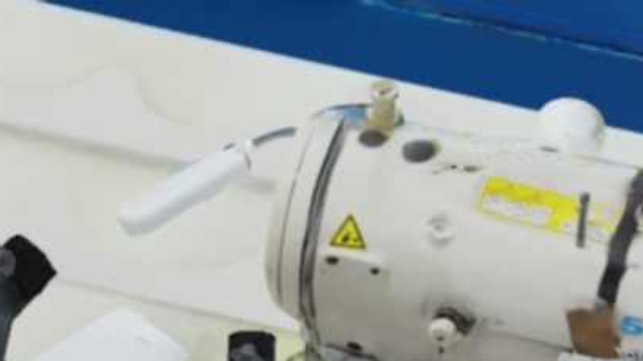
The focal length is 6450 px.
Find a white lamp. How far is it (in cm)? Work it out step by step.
Location: (144, 224)
Endpoints: (123, 230), (244, 151)
Size in pixels = √((244 − 123)² + (230 − 151)²) = 145 px
Real size ≈ 8.6 cm
Distance from the camera = focal length × real size / size in pixels = 6450 × 8.6 / 145 = 382.6 cm
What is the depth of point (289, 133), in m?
3.737
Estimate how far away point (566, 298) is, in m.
3.560
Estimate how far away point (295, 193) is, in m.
3.597
